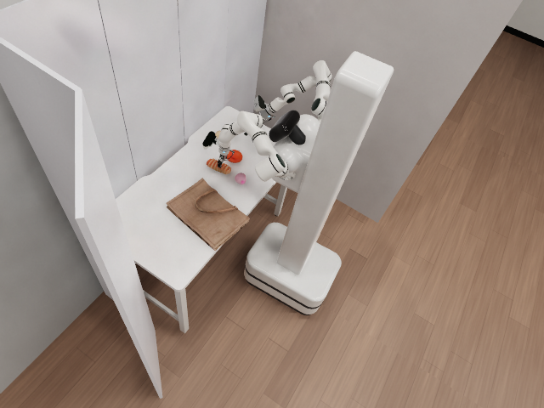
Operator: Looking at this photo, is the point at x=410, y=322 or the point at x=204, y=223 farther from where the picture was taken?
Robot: The farther one is the point at x=410, y=322.
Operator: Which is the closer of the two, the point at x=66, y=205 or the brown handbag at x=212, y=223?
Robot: The point at x=66, y=205, by the look of it.
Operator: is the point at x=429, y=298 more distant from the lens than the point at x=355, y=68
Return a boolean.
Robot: true
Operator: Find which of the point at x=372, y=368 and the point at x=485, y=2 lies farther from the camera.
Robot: The point at x=372, y=368 is the more distant one.
